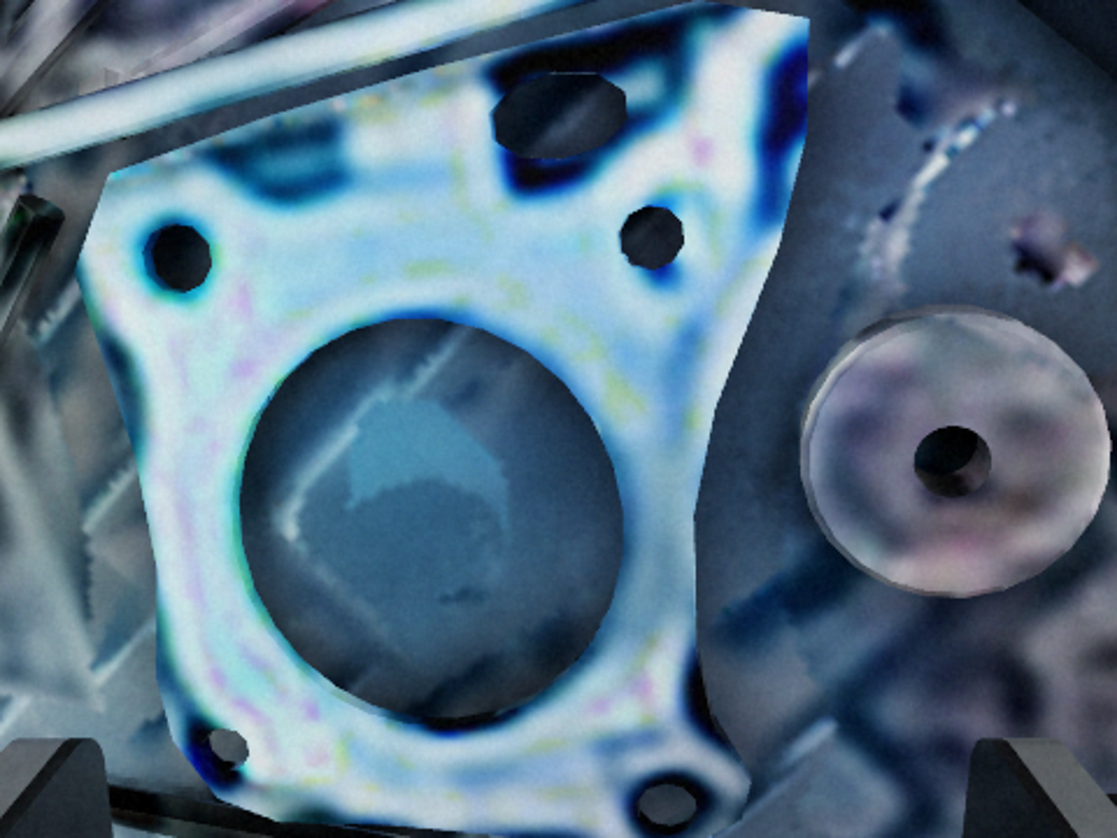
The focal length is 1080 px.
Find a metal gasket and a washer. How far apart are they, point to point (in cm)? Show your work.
Metal gasket: pixel (427, 236), depth ≈ 12.0 cm
Washer: pixel (852, 406), depth ≈ 11.7 cm
Difference in the image plane ≈ 5.0 cm
Depth difference = 12.0 − 11.7 = 0.3 cm
Total distance = √(difference in the image plane² + depth difference²) = √(5.0² + 0.3²) = 5.0 cm
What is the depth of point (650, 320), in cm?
11.7
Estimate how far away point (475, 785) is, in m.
0.134
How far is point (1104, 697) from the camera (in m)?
0.128
